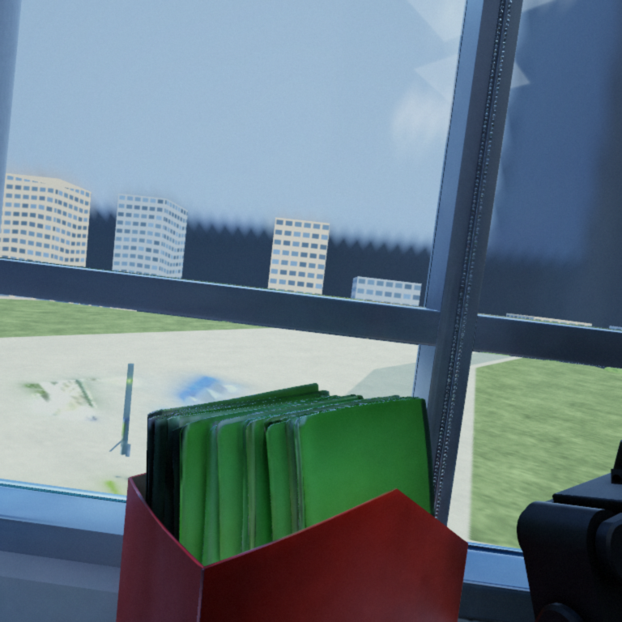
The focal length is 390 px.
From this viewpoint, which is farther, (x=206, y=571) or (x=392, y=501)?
(x=392, y=501)

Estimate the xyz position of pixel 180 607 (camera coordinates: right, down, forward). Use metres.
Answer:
(-0.095, 0.214, 0.284)

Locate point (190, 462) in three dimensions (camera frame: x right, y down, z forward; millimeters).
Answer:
(-109, 137, 356)

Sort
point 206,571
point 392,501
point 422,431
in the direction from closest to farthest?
point 206,571 < point 392,501 < point 422,431

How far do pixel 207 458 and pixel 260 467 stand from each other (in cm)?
5.7

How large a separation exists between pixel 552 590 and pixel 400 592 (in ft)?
0.57

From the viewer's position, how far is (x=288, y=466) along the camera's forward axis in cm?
41.0

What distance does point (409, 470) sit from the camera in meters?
0.53

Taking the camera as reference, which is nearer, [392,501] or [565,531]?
[565,531]

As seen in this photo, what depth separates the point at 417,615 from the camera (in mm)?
459

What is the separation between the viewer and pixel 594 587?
0.28 m

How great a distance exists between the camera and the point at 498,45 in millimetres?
625

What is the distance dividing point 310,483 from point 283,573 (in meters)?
0.11

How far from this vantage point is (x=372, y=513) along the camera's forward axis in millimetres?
376

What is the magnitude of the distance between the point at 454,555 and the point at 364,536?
213 mm

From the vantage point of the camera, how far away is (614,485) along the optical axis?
1.182ft

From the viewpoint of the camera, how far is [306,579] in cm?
32.6
